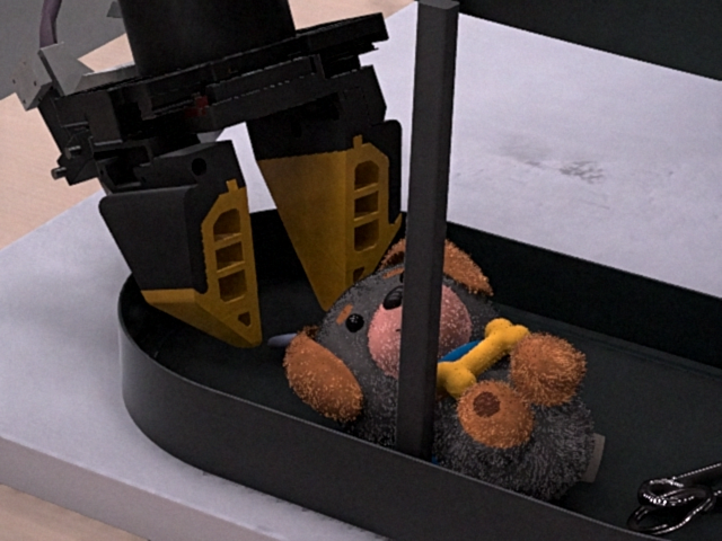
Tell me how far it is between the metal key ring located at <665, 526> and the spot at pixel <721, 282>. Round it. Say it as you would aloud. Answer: eight inches
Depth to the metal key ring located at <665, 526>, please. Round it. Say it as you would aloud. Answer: thirty inches
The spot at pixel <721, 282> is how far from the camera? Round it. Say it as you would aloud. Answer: thirty-seven inches
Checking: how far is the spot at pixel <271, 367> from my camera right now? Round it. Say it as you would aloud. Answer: thirty-four inches
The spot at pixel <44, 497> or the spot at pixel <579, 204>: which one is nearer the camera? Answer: the spot at pixel <44, 497>
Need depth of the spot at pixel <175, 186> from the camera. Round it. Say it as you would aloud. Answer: thirty-two inches
